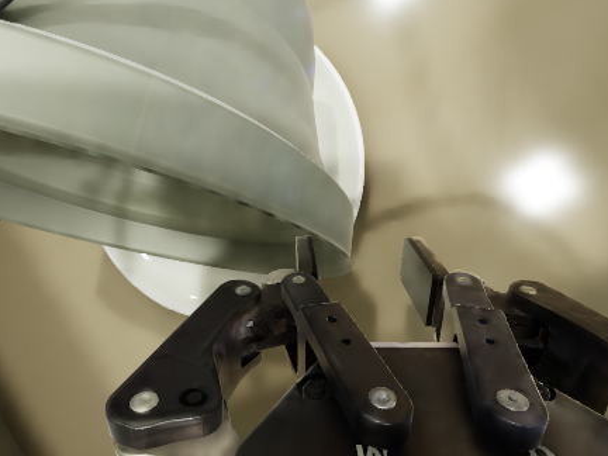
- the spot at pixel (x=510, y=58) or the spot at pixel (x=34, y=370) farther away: spot at pixel (x=34, y=370)
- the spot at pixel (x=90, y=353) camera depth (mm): 322
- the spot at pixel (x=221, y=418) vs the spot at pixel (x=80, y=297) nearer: spot at pixel (x=221, y=418)
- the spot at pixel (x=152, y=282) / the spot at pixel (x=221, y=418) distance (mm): 214
